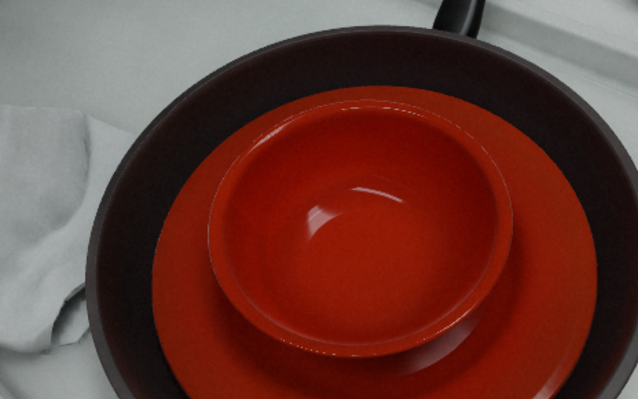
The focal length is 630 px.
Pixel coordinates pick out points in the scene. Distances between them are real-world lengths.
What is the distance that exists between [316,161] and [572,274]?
0.543ft

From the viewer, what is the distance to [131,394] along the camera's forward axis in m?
0.31

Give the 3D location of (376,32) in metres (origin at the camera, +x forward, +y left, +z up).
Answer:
(0.434, -0.040, 0.116)

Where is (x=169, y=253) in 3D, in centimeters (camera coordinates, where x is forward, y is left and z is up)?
(38.9, 9.2, -3.3)

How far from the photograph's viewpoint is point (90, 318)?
33.4cm

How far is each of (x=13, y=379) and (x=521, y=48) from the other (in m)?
0.42

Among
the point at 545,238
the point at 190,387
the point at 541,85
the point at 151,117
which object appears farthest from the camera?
the point at 151,117

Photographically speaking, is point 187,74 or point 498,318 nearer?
point 498,318

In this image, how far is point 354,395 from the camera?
34.0 cm

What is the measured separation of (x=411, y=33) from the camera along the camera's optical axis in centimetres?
42.9

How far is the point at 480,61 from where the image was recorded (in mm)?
419

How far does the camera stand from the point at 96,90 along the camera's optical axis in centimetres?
52.1

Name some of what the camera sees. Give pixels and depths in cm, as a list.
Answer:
- red bowl [340,219]: 40.3 cm

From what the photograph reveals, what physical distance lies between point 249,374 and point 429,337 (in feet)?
0.35

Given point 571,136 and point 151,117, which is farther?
point 151,117

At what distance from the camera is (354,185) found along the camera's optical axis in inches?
16.13

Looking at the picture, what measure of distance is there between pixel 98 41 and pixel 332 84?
9.15 inches

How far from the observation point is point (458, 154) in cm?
36.5
